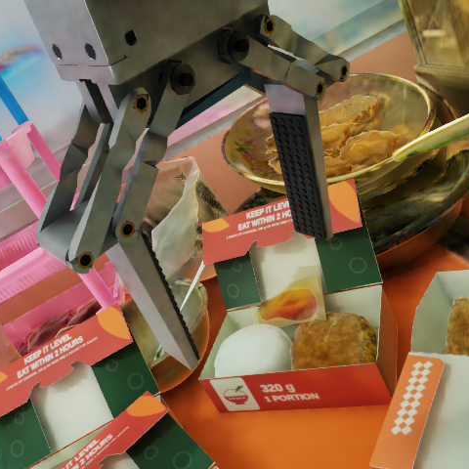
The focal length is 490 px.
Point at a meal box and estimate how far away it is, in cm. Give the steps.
Pixel: (39, 417)
Edges: (41, 347), (89, 432)
Span in the image = √((89 − 41)² + (432 − 347)²) = 98 px
Actual span ≈ 10.6 cm
Distance = focal length × actual span / span in the image = 490 × 10.6 / 98 = 53.0 cm
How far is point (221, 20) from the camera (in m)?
0.165
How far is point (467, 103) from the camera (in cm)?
63.8
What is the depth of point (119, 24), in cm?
14.2
